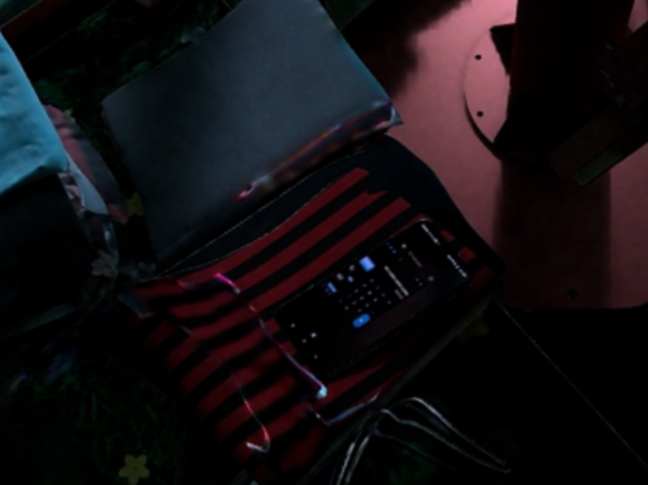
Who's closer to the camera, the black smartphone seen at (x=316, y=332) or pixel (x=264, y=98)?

the black smartphone seen at (x=316, y=332)

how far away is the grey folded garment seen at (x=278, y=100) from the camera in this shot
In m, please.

0.954 m

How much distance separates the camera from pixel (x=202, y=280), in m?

0.852 m

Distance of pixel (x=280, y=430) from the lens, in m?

0.780 m

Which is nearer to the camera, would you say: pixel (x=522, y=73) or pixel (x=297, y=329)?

pixel (x=297, y=329)

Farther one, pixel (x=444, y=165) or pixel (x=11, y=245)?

pixel (x=444, y=165)

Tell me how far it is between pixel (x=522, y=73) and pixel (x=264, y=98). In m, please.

0.400 m

